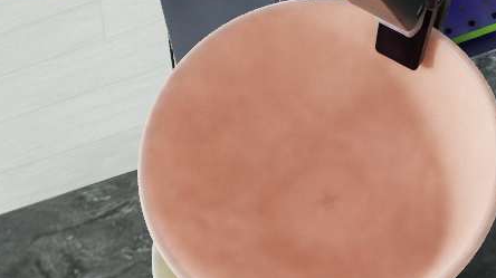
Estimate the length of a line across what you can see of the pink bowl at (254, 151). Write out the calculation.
Actual size ≈ 14.9 cm
Opposite edges: (149, 112), (491, 226)
Apparent size = sqrt((491 - 149)^2 + (226 - 112)^2) = 360 px
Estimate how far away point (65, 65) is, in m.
1.788
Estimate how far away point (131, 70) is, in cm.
172.3
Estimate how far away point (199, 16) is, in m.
0.709
